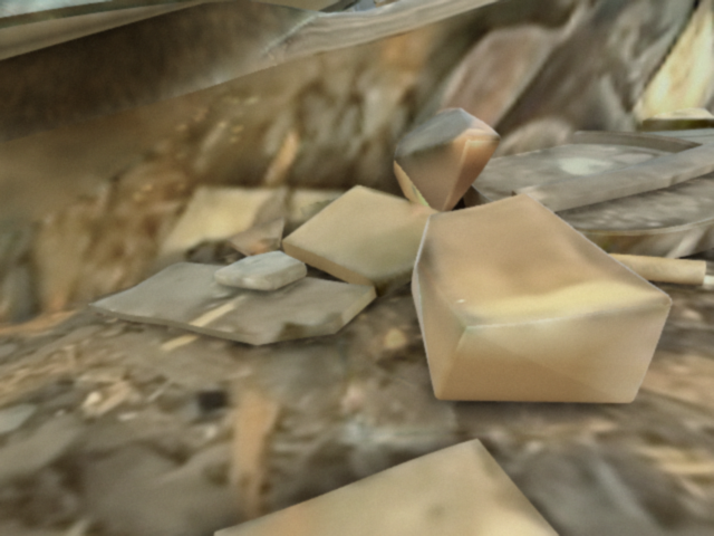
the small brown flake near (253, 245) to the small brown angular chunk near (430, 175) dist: 8.0 centimeters.
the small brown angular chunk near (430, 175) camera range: 15.9 centimeters.
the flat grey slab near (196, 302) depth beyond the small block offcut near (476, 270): 6.8 centimeters.
